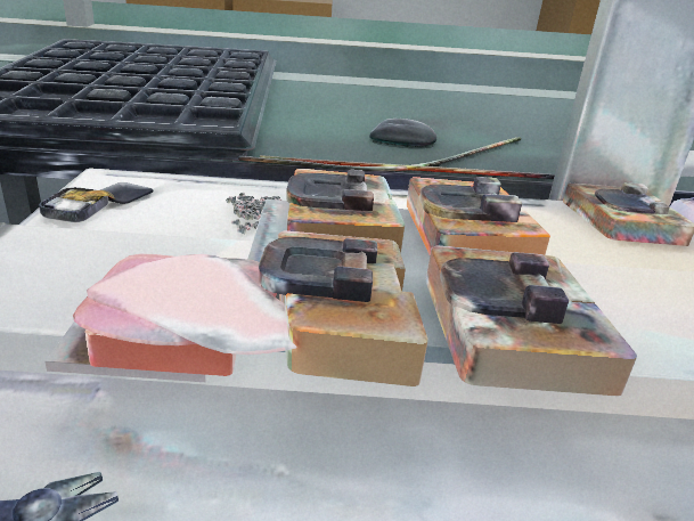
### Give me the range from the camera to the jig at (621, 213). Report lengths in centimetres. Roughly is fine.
Around 48 centimetres.

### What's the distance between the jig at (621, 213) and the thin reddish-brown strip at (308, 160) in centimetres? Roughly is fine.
Around 28 centimetres.

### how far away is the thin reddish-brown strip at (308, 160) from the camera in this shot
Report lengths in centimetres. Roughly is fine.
Around 56 centimetres.

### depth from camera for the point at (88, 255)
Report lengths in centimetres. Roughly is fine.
Around 33 centimetres.

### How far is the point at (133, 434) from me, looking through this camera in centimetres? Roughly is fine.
Around 25 centimetres.

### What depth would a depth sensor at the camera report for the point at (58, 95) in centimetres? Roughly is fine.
Around 65 centimetres.

